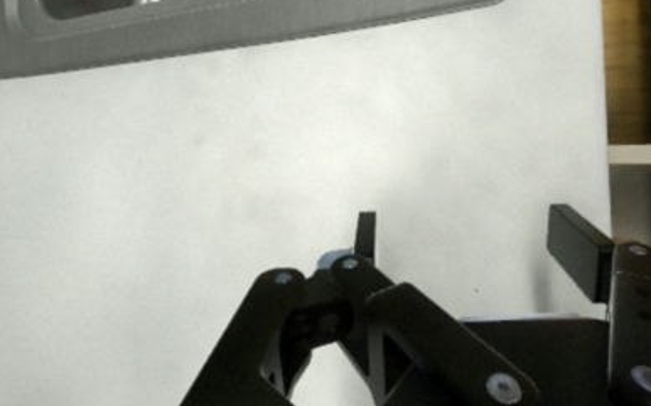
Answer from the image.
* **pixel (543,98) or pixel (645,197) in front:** pixel (543,98)
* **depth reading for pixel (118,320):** 33.2 centimeters
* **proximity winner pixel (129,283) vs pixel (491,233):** pixel (491,233)
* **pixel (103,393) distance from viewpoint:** 33.8 centimeters
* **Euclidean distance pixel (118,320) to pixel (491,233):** 28.1 centimeters
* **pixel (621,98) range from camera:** 80.7 centimeters
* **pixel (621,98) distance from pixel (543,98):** 90.3 centimeters
